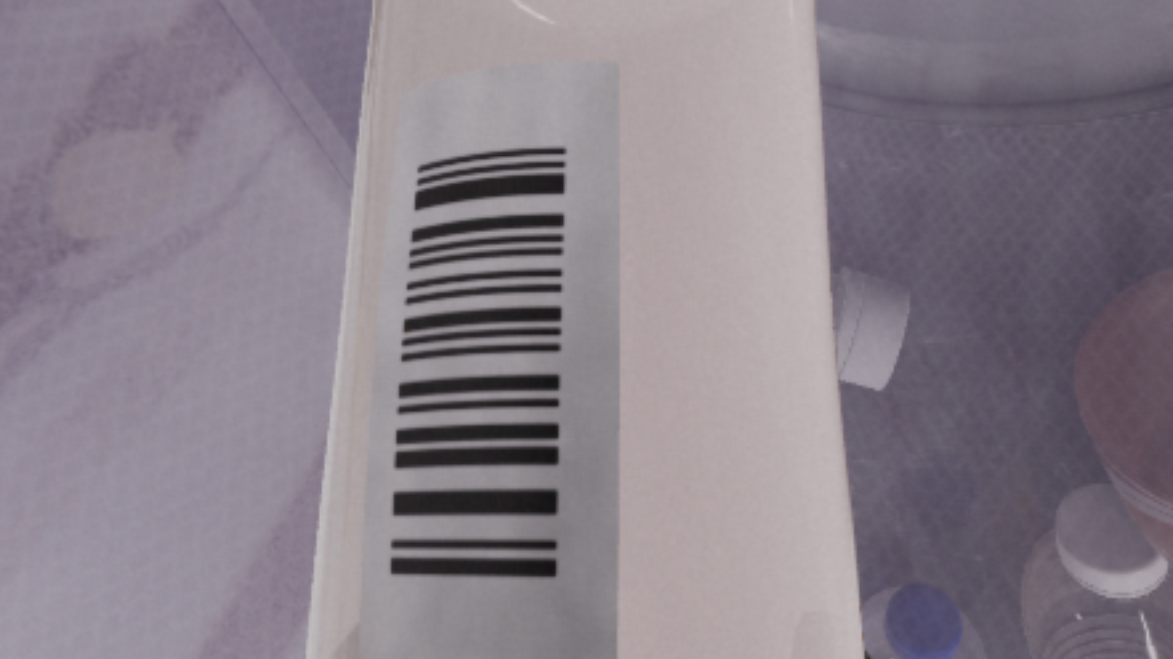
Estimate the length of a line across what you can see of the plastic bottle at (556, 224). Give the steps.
True size: about 4.7 cm
Opposite edges: (351, 224), (829, 224)
Size in pixels = 829 - 351 = 478 px
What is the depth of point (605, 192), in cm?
7.6
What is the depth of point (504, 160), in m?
0.078
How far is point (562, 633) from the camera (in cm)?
6.5
